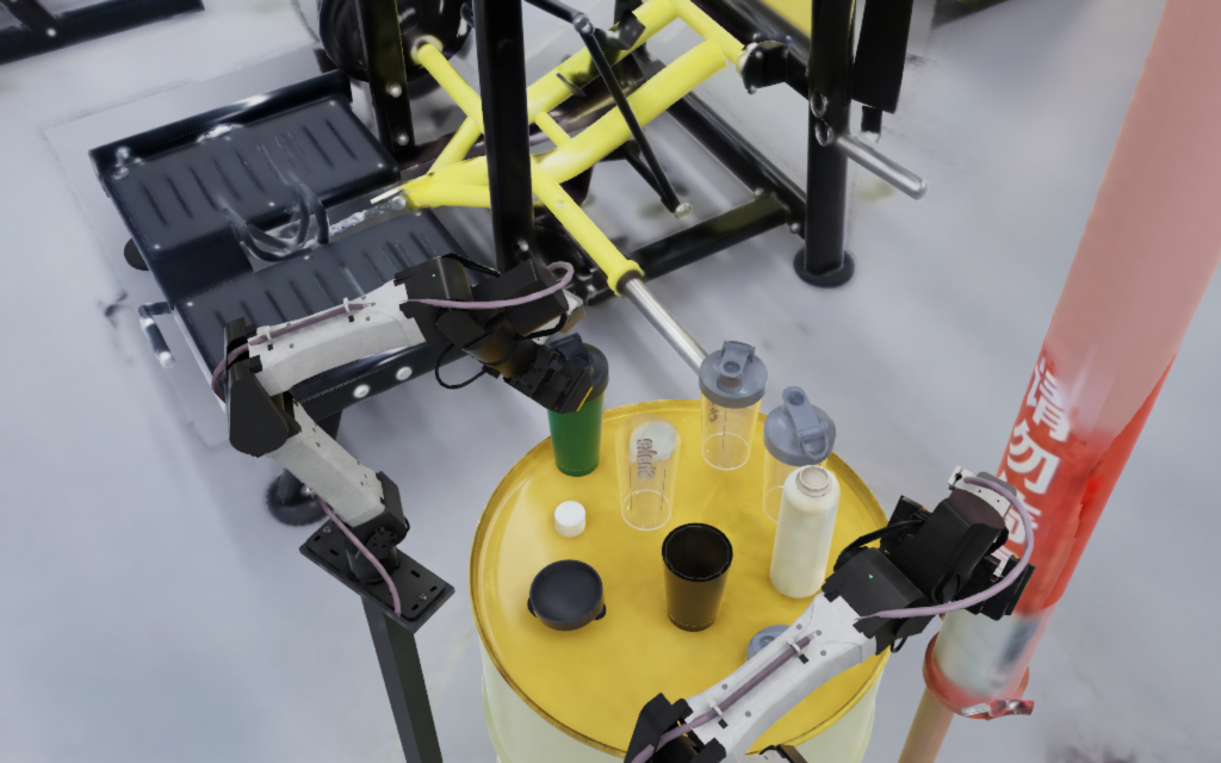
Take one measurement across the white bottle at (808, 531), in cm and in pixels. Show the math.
Physical size ≈ 6.9 cm
Edges: (777, 526), (832, 536)
Apparent size = sqrt((832 - 777)^2 + (536 - 526)^2) = 56 px
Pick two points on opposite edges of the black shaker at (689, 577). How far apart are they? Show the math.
Physical size ≈ 8.0 cm
Edges: (662, 577), (727, 577)
Apparent size = 727 - 662 = 65 px
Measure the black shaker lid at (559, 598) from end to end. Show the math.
Physical size ≈ 10.0 cm
Edges: (530, 612), (600, 579)
Apparent size = sqrt((600 - 530)^2 + (612 - 579)^2) = 77 px
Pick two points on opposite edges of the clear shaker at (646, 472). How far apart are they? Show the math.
Physical size ≈ 7.8 cm
Edges: (617, 472), (676, 472)
Apparent size = 676 - 617 = 59 px
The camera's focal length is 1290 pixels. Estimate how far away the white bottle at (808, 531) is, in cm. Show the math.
Depth = focal length * physical size / apparent size = 1290 * 6.9 / 56 = 158.9 cm
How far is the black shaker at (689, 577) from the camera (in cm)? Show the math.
Depth = focal length * physical size / apparent size = 1290 * 8.0 / 65 = 158.8 cm
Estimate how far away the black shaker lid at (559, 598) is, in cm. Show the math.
Depth = focal length * physical size / apparent size = 1290 * 10.0 / 77 = 167.5 cm
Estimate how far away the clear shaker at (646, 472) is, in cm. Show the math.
Depth = focal length * physical size / apparent size = 1290 * 7.8 / 59 = 170.5 cm
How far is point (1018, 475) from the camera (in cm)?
137.5
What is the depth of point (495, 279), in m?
1.416
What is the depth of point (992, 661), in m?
1.604
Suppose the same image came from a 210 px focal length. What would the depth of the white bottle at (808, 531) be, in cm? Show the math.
Depth = focal length * physical size / apparent size = 210 * 6.9 / 56 = 25.9 cm
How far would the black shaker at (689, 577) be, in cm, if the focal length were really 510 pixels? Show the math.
Depth = focal length * physical size / apparent size = 510 * 8.0 / 65 = 62.8 cm
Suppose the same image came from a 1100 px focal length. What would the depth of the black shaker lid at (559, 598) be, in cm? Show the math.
Depth = focal length * physical size / apparent size = 1100 * 10.0 / 77 = 142.9 cm
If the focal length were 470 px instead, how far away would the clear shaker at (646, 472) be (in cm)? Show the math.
Depth = focal length * physical size / apparent size = 470 * 7.8 / 59 = 62.1 cm
